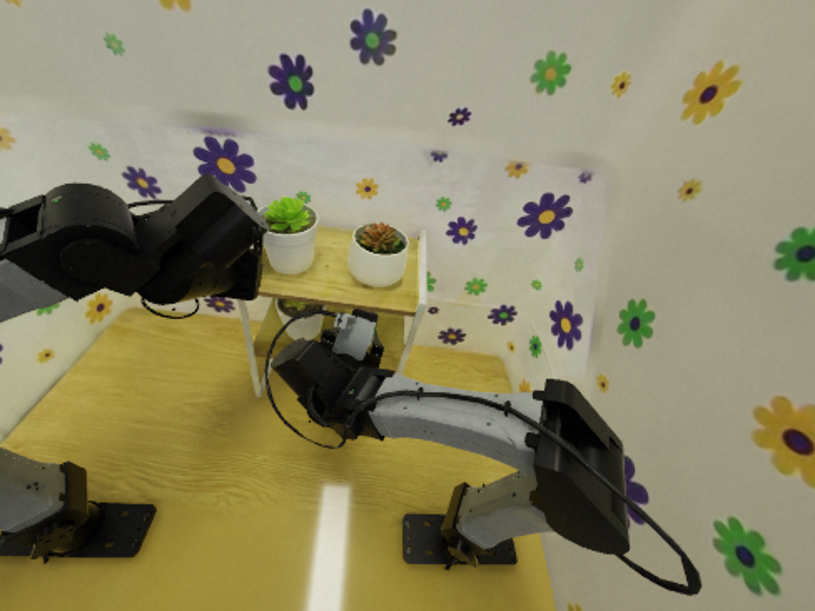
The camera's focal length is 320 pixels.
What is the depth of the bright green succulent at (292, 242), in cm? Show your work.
Physical size ≈ 12.1 cm
Edges: (284, 195), (298, 273)
Apparent size = sqrt((298 - 284)^2 + (273 - 195)^2) = 79 px
Distance = focal length * physical size / apparent size = 320 * 12.1 / 79 = 49.0 cm
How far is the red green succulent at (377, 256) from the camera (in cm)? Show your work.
Physical size ≈ 10.3 cm
Edges: (372, 285), (384, 223)
Apparent size = sqrt((384 - 372)^2 + (285 - 223)^2) = 63 px
Distance = focal length * physical size / apparent size = 320 * 10.3 / 63 = 52.3 cm
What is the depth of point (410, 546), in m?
0.550
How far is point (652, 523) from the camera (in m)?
0.215
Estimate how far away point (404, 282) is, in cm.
55.3
